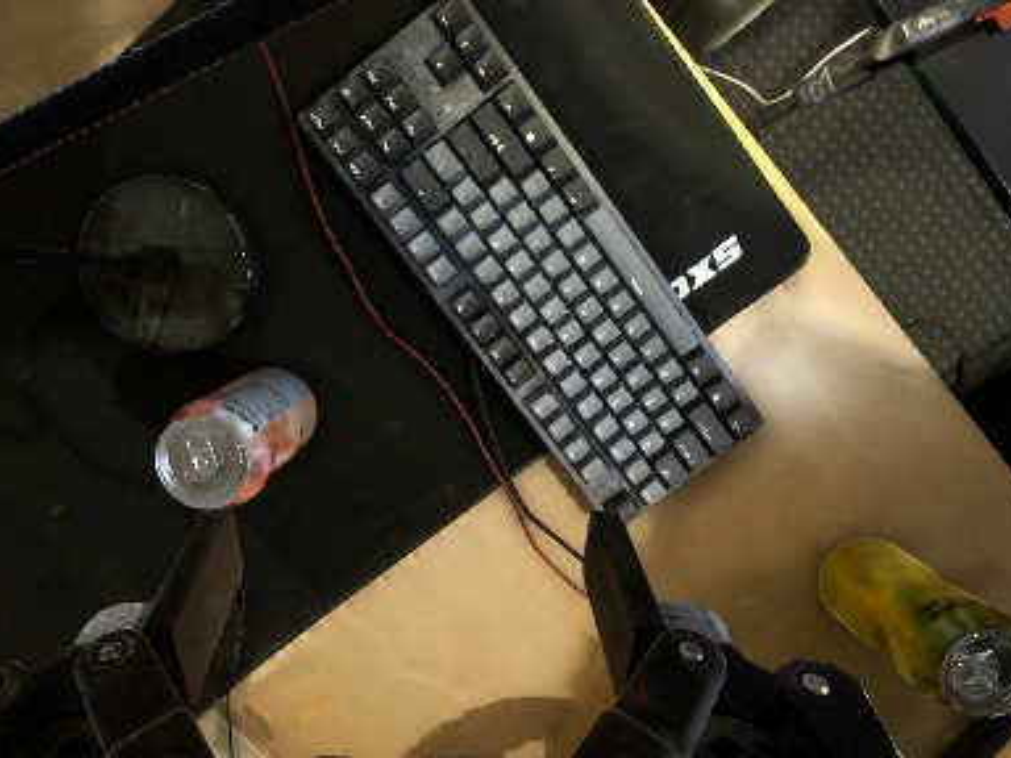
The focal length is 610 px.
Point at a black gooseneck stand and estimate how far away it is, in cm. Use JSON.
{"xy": [140, 248], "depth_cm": 41.8}
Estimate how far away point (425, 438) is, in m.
0.457
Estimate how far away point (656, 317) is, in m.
0.408
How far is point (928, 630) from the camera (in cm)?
36.1
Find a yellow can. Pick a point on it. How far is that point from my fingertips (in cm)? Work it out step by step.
Where the fingertips would meet: at (413, 504), depth ≈ 16.3 cm
Yellow can: at (943, 625), depth ≈ 35.8 cm
Forward = object depth - fingertip depth = 35.8 - 16.3 = 19.5 cm
Right of the fingertips ≈ 30.2 cm
Down from the fingertips ≈ 11.0 cm
Total distance = √(forward² + right² + down²) = √(19.5² + 30.2² + 11.0²) = 37.6 cm
